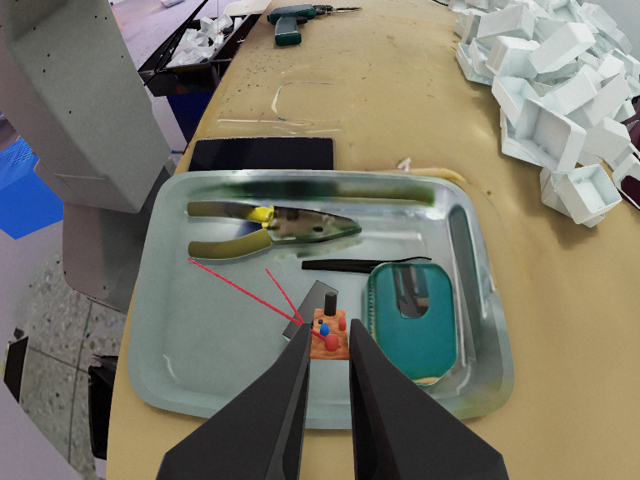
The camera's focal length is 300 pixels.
Input: How far away from the viewer does the circuit board at [335, 328] sit? Round it.
Output: Approx. 0.12 m.
Input: Does the camera see the white enclosure at [500, 24] at a greater distance than point [571, 199]? Answer yes or no.
Output: Yes.
Input: depth from camera for point [505, 328]
Round it.
Output: Approx. 0.20 m.
